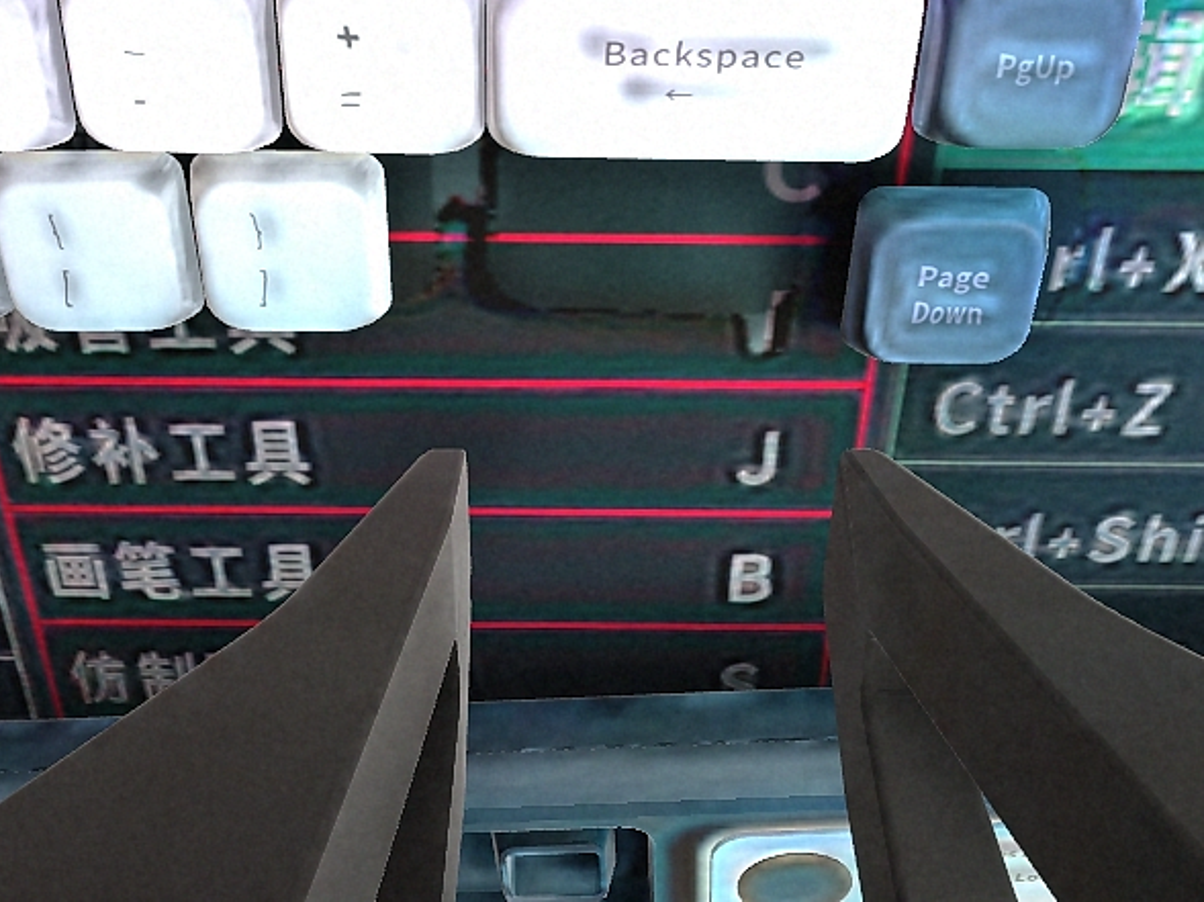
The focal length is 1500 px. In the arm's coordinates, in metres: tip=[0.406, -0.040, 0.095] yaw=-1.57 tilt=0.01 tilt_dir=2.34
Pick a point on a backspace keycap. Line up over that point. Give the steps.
Backspace keycap: at (736, 88)
Going straight down, the gripper lands at: (629, 263)
Gap right in the picture ≈ 0.008 m
Gap up in the picture ≈ 0.023 m
Picture right, in the arm's axes = (cos(yaw), sin(yaw)) = (cos(-1.57), sin(-1.57)) = (0.001, -1.000)
Picture up, in the arm's axes = (-sin(yaw), cos(yaw)) = (1.000, 0.001)
Move = gap right × picture right + gap up × picture up = 0.008 × (0.001, -1.000) + 0.023 × (1.000, 0.001) = (0.023, -0.008) m
Goal = tip + move = (0.406, -0.040) + (0.023, -0.008) = (0.429, -0.048) m
Length of the move = √(0.023² + (-0.008)²) = 0.024 m
Lined up to begin with (within 0.02 m)? 0.024 ≥ 0.02, so no
